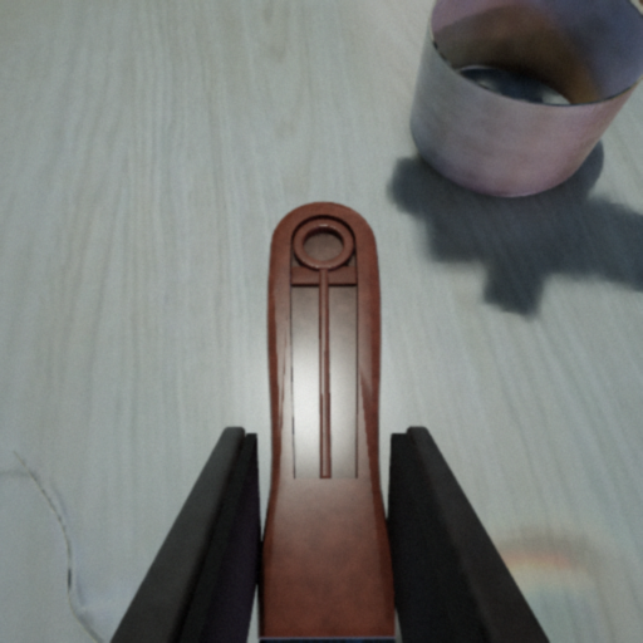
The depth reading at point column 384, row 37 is 12.7 inches.
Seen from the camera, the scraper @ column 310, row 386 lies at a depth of 4.0 inches.
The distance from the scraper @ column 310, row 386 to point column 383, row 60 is 11.6 inches.
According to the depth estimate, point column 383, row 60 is 12.3 inches from the camera.
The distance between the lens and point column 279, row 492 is 3.4 inches.
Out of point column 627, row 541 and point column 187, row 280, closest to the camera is point column 627, row 541.
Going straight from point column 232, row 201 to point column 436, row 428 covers 6.8 inches.
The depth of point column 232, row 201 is 10.4 inches.
